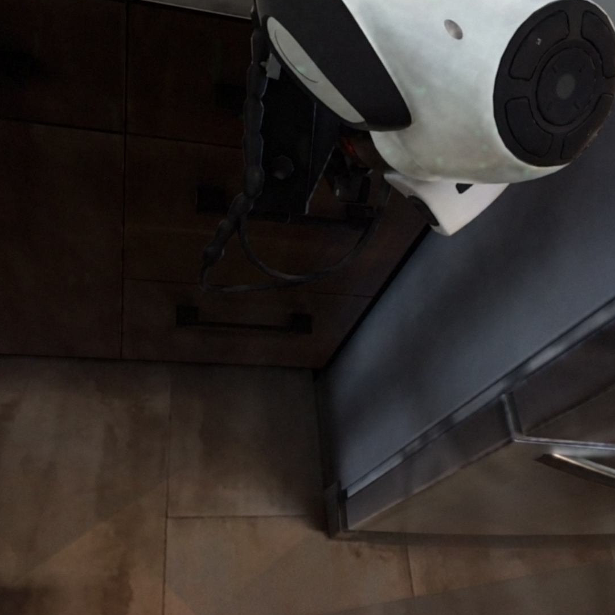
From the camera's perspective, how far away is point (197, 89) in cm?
59.3

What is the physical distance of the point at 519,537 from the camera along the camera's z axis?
1255 millimetres

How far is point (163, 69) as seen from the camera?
0.569 meters

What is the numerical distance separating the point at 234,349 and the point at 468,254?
51.6 centimetres

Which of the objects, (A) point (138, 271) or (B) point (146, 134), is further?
(A) point (138, 271)

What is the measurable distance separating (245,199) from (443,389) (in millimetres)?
458

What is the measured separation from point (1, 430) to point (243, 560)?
0.491 metres

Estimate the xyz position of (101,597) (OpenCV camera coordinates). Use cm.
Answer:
(-34.2, 48.0, 99.9)

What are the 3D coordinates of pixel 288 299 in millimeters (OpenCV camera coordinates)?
(-30, -13, 964)

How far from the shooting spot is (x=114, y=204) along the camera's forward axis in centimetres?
73.2

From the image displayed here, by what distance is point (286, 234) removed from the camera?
81.3 cm

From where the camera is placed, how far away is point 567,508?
0.923 metres

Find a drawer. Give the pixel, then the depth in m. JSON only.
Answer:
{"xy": [233, 329], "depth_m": 0.966}

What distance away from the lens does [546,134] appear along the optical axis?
0.888ft

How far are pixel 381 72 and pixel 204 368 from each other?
3.353ft

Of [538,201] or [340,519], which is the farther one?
[340,519]

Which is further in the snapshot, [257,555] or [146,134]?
[257,555]

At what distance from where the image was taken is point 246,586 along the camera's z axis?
1069 millimetres
